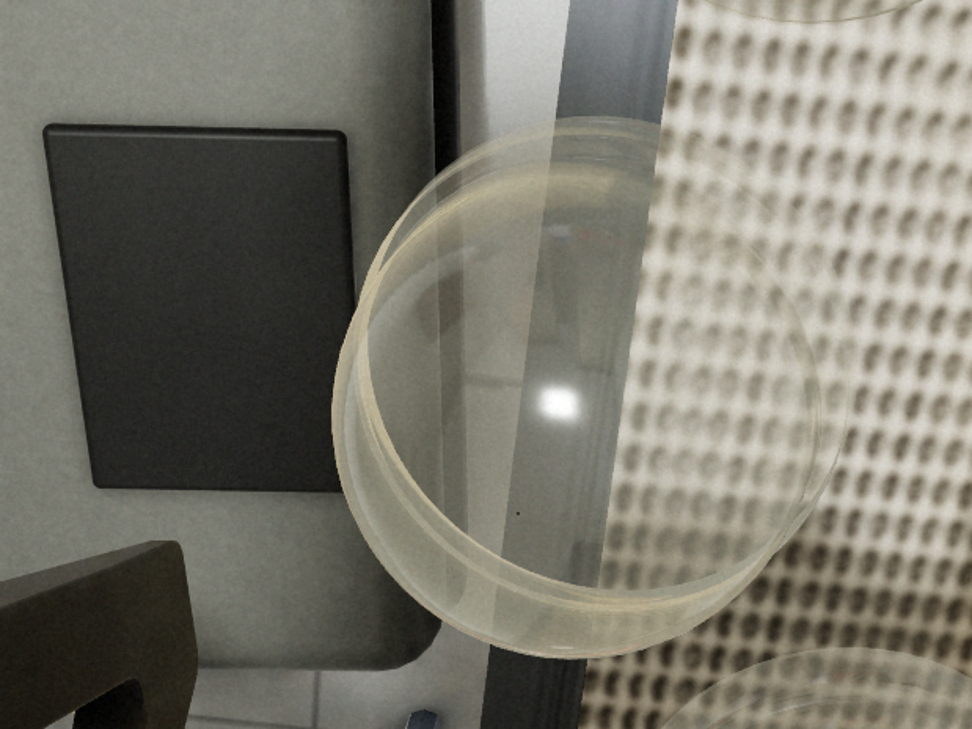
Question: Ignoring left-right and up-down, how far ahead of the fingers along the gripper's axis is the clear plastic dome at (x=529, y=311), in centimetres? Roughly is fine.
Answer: Estimated 3 centimetres.

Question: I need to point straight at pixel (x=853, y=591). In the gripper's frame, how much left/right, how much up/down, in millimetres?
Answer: Go 38 millimetres to the right and 41 millimetres down.

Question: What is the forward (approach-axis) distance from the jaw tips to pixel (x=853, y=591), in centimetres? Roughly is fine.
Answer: Estimated 7 centimetres.

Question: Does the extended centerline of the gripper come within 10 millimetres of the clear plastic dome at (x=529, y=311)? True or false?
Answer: false

